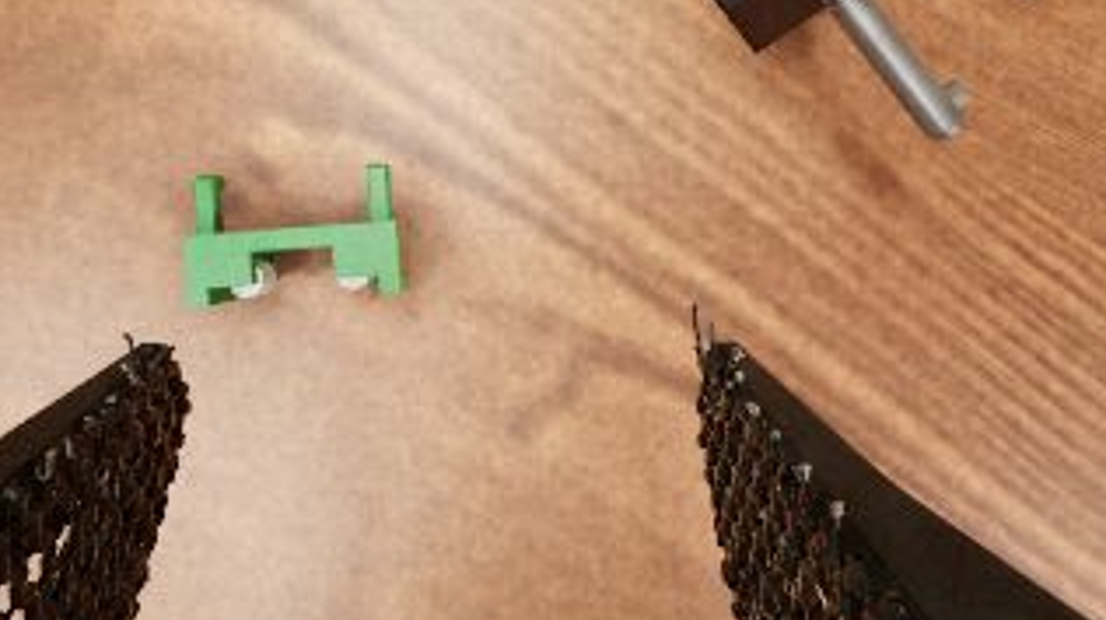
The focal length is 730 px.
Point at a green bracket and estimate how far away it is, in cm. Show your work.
Location: (239, 253)
Opposite edges: (182, 243), (405, 226)
Apparent size = √((405 − 182)² + (243 − 226)²) = 224 px
Physical size ≈ 6.0 cm
Depth = focal length × physical size / apparent size = 730 × 6.0 / 224 = 19.6 cm
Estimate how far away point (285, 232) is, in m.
0.199
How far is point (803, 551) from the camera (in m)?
0.072
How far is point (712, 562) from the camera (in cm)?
22.5
